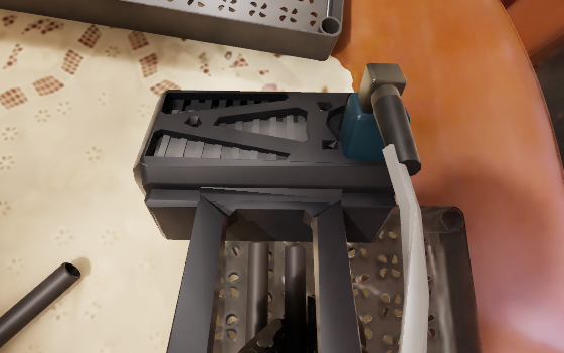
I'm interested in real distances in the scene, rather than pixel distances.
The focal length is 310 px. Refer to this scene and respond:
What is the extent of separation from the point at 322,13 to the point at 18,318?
0.301 metres

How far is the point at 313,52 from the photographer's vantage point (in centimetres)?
23.9

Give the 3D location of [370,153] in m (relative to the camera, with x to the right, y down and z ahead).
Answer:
(0.020, -0.005, 0.071)

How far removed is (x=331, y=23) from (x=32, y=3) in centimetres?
22.1

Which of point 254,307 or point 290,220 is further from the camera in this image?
point 254,307

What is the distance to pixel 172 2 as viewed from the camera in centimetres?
24.3

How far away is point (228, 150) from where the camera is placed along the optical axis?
0.076 m

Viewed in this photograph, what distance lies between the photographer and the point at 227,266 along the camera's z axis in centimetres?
20.4

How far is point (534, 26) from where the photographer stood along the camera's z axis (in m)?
0.280

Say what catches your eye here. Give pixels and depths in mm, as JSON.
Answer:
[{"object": "black rod", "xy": [64, 271], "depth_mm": 183}, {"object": "black tray", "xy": [171, 24], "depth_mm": 224}]

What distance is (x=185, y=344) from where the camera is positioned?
5.2 cm

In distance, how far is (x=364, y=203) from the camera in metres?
0.073

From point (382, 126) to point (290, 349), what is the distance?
0.170m

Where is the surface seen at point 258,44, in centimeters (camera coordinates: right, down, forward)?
(-1.8, -10.3, 23.6)

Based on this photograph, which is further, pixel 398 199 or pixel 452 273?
pixel 452 273

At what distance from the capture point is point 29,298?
0.178 m

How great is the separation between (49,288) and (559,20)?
427 mm

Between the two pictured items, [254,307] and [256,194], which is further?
[254,307]
